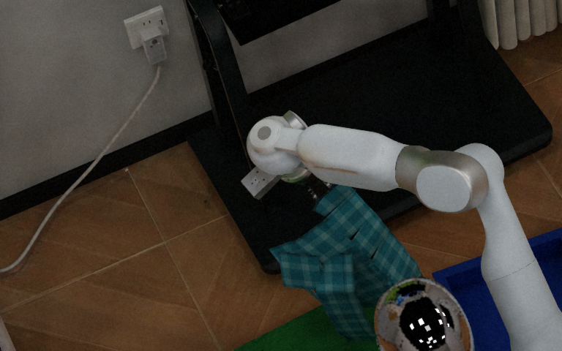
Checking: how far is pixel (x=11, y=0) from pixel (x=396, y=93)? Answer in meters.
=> 0.90
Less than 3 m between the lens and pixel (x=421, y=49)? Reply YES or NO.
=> NO.
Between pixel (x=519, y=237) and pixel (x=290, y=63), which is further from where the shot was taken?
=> pixel (x=290, y=63)
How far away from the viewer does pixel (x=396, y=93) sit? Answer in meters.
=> 4.58
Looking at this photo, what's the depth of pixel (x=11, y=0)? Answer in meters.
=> 4.18
